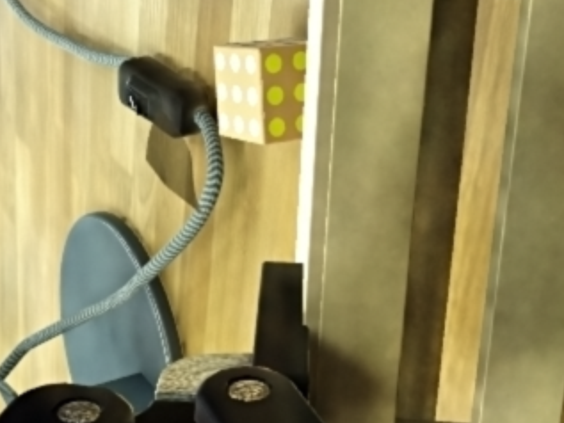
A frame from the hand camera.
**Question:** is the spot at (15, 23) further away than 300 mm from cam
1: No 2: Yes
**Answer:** 2

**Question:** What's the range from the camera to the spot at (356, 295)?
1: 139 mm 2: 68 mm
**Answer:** 1

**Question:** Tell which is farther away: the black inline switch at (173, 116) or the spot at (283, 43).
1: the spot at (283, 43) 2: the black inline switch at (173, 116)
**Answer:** 2

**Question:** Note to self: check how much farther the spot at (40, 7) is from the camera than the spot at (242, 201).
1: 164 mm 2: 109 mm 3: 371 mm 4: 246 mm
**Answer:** 1

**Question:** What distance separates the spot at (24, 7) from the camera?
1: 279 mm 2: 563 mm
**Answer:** 2

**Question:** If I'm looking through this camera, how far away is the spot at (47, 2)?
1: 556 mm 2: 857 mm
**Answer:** 1

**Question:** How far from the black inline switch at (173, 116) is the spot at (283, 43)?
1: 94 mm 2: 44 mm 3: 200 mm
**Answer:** 1

